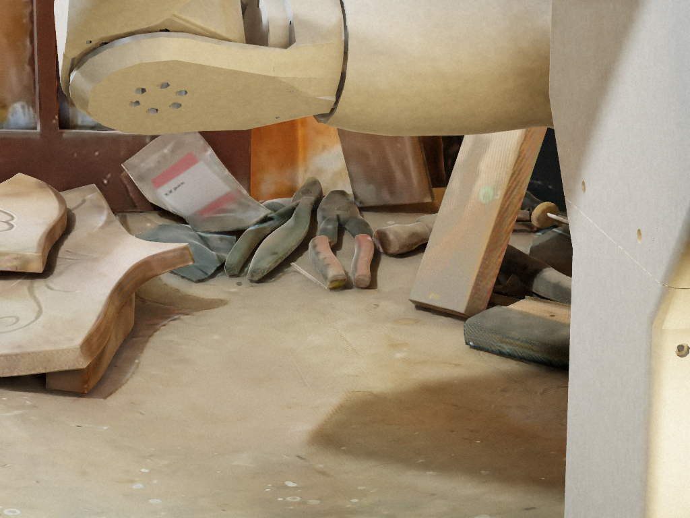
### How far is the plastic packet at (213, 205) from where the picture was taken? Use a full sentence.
Along the camera's viewing axis, the plastic packet at (213, 205) is 2.2 m out.

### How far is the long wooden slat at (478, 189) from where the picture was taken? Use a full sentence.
Along the camera's viewing axis, the long wooden slat at (478, 189) is 2.0 m out.

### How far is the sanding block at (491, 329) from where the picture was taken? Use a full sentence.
Along the camera's viewing axis, the sanding block at (491, 329) is 1.9 m out.

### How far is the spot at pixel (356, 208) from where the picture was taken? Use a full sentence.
Along the camera's viewing axis, the spot at pixel (356, 208) is 2.2 m out.

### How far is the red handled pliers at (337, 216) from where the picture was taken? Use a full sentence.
Along the camera's viewing axis, the red handled pliers at (337, 216) is 2.2 m out.

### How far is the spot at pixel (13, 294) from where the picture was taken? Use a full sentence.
Along the camera's viewing axis, the spot at pixel (13, 294) is 2.0 m out.

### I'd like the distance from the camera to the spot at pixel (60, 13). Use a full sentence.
The distance between the lens and the spot at pixel (60, 13) is 1.6 m.

